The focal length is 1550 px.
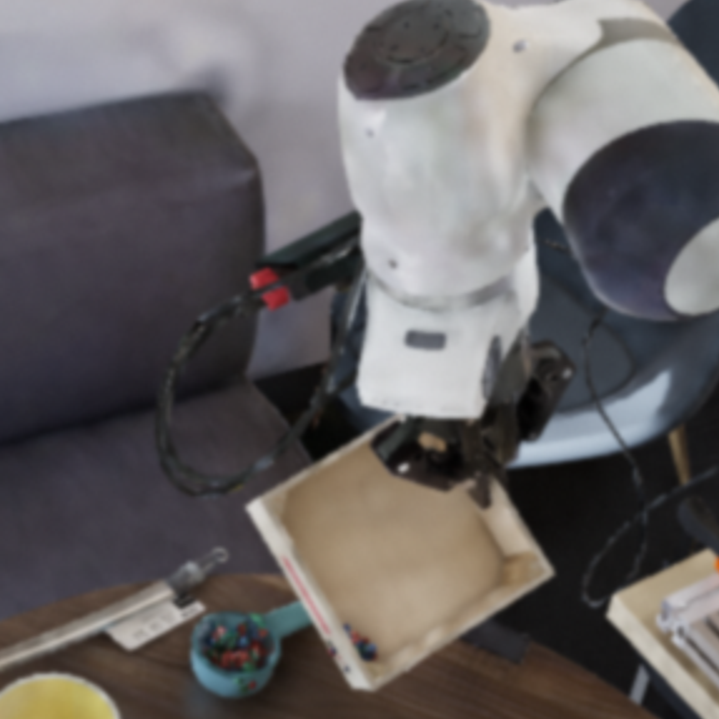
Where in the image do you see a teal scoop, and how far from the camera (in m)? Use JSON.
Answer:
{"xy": [209, 672], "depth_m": 1.078}

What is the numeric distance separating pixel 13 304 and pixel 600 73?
4.631 feet

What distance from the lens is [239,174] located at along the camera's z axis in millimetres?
2135

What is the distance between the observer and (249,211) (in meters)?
2.146

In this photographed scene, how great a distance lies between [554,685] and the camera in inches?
45.02

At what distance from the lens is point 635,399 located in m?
2.308

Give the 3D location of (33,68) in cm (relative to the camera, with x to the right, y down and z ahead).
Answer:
(-44.2, -39.5, 207.3)

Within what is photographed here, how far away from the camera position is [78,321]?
81.46 inches

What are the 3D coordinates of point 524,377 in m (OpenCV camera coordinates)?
(0.090, 0.009, 0.861)

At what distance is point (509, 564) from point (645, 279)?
0.346 metres

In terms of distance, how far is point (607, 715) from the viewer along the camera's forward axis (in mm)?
1129

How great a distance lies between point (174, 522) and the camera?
2063 mm

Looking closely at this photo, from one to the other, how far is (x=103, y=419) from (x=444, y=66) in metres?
1.605

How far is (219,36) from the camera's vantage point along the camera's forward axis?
7.141 ft

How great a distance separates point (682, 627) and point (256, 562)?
68.3cm
